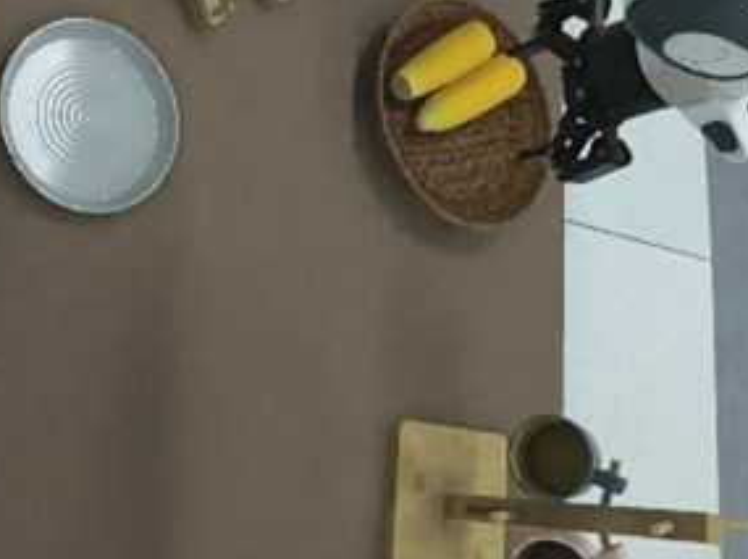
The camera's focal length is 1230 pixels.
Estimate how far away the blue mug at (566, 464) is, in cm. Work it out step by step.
Actual size ≈ 7.6 cm
Opposite edges: (566, 419), (566, 497)
Apparent size = 497 - 419 = 78 px
Depth = focal length × actual size / apparent size = 1230 × 7.6 / 78 = 119.8 cm
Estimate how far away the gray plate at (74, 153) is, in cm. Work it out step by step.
Actual size ≈ 18.5 cm
Opposite edges: (89, 19), (89, 212)
Apparent size = 212 - 19 = 193 px
Depth = focal length × actual size / apparent size = 1230 × 18.5 / 193 = 117.9 cm
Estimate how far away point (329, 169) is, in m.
1.33
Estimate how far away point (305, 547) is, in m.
1.21
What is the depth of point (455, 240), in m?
1.42
